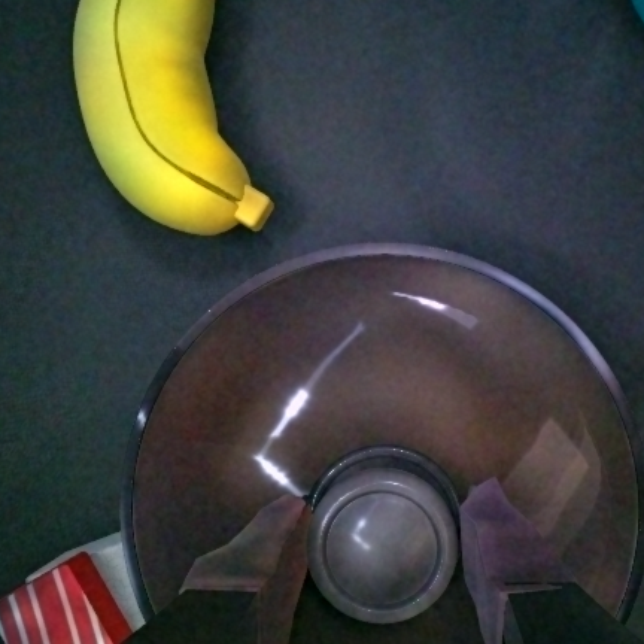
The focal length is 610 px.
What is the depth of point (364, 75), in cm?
19.8
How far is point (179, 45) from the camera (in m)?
0.170
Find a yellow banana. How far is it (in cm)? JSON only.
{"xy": [179, 136], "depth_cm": 16.5}
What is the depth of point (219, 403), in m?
0.129
